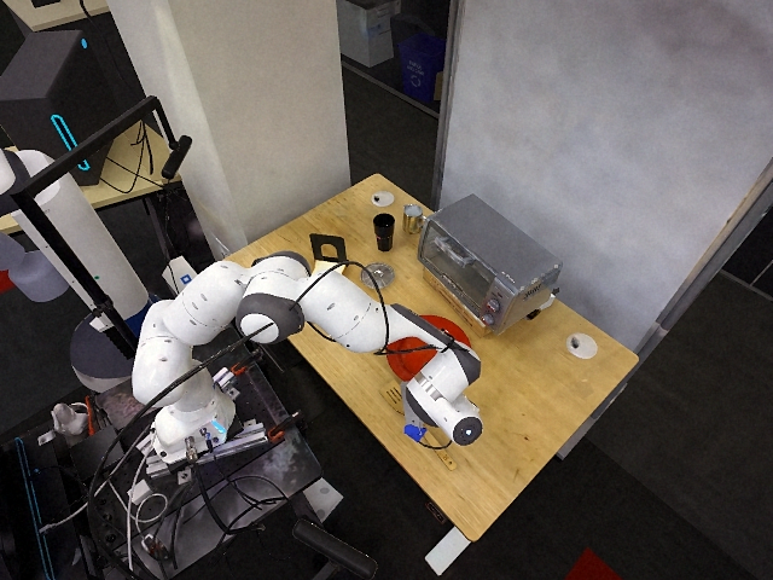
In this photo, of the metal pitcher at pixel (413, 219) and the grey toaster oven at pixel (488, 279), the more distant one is the metal pitcher.
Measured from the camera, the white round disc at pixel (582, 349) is 1.43 metres away.
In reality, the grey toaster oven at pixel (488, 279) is 0.28 metres wide.
